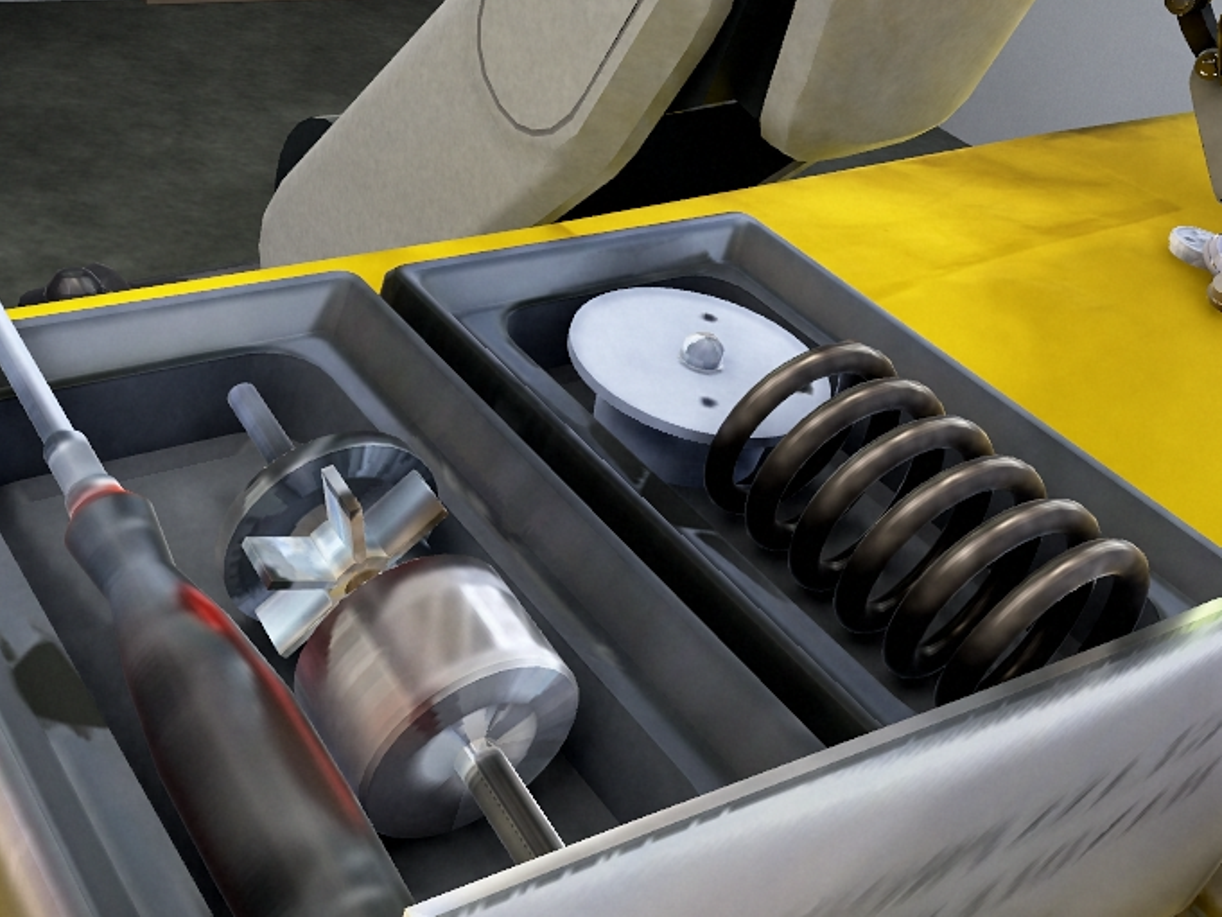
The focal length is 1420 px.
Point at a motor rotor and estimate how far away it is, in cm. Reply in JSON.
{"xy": [467, 720], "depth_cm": 23.0}
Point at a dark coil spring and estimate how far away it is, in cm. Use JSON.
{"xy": [865, 374], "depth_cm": 32.3}
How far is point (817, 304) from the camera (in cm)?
38.8
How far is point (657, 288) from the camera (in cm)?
38.0
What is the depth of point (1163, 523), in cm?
32.3
